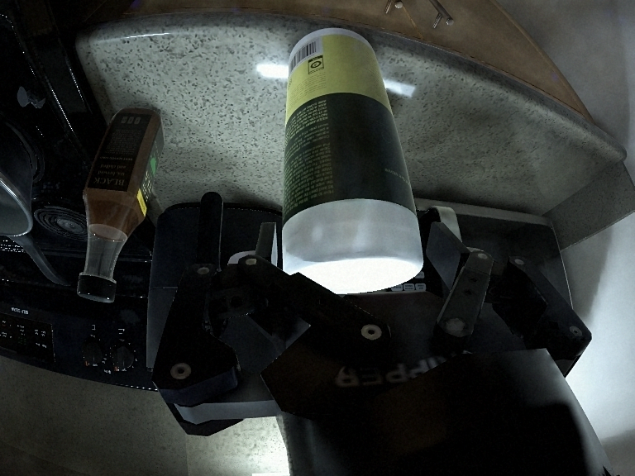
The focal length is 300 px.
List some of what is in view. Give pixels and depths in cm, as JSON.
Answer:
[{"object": "white capped container", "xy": [342, 69], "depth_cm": 19.1}, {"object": "cabinet door", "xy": [513, 55], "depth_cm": 41.0}, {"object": "brown bottle", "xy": [114, 180], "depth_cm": 24.4}]

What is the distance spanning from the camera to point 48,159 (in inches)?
10.30

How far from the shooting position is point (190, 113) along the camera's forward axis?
1.018 feet

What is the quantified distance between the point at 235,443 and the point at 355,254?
0.678 metres

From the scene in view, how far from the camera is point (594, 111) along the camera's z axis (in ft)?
1.371

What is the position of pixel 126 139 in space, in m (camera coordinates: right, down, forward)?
(-0.201, -0.104, 0.263)

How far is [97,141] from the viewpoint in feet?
0.919

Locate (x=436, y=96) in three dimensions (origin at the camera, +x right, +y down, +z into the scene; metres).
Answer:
(0.135, -0.161, 0.299)

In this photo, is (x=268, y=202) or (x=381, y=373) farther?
(x=268, y=202)

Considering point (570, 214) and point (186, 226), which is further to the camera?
point (570, 214)

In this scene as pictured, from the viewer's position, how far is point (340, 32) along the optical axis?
0.706ft

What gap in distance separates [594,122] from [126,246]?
1.032 metres

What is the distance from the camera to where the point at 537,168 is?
1.368 ft

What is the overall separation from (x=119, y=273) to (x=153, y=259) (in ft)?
0.608

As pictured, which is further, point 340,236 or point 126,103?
point 126,103

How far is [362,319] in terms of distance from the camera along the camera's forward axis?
0.080 m

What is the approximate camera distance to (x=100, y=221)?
23.3 centimetres

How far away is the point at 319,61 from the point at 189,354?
0.691ft
